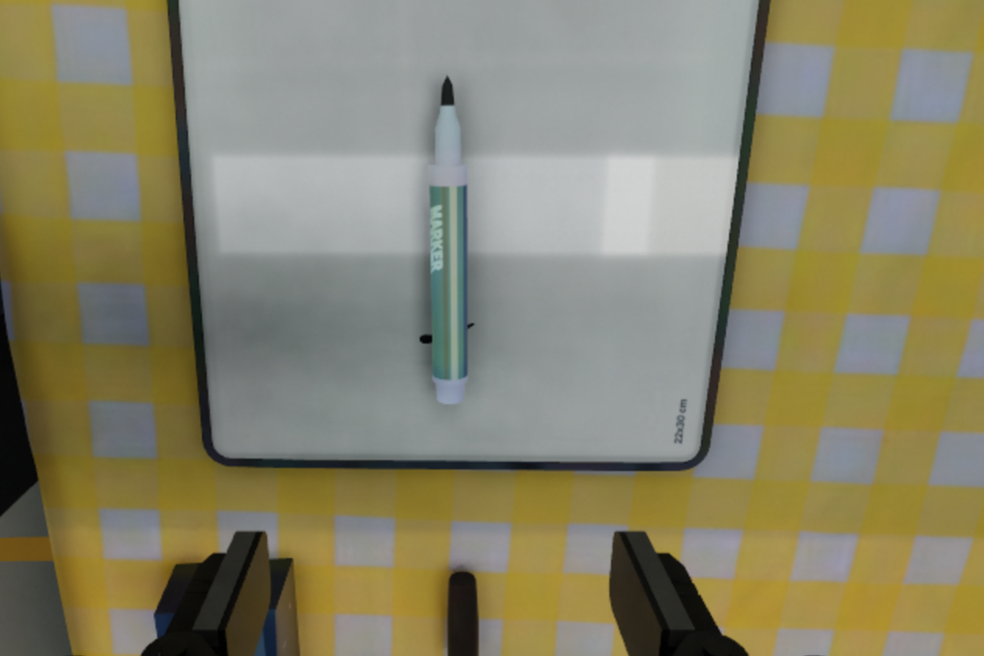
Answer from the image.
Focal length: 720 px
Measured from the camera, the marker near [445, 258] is 287 millimeters away.
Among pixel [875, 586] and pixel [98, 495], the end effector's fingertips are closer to pixel [98, 495].
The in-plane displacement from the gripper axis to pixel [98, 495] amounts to 157 millimeters left and 67 millimeters down.
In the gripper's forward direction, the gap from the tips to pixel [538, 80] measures 138 millimeters.
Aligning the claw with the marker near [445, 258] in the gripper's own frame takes 4 millimeters right and 50 millimeters up.
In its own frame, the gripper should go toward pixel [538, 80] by 40 millimeters right and 118 millimeters up.
